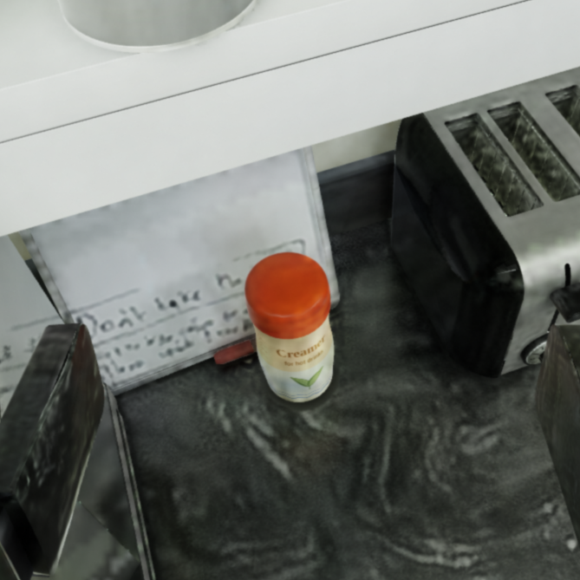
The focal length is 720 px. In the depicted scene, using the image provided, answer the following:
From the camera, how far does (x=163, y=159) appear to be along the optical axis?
0.294 metres

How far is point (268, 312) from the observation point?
607mm

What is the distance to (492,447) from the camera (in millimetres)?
702

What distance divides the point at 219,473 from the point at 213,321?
0.501 ft

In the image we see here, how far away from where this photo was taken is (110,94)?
0.261 meters

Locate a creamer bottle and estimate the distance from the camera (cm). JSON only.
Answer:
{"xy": [313, 361], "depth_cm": 67.5}

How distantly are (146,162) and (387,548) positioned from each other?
1.601ft

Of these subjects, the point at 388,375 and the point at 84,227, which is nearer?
the point at 84,227

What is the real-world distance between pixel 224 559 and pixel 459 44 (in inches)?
20.70

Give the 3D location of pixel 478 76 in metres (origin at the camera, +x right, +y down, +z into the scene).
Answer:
(0.085, -0.096, 0.314)

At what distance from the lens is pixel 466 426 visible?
0.716 meters

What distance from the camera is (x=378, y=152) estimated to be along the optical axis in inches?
31.38

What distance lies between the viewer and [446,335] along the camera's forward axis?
0.739 metres

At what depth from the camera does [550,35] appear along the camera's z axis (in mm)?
307

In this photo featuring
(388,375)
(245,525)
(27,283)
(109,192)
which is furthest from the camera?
(388,375)

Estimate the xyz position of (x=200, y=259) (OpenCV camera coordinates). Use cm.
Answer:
(-8.7, -3.0, 70.7)

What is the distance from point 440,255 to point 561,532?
275mm

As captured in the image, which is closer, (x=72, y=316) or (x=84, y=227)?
(x=84, y=227)
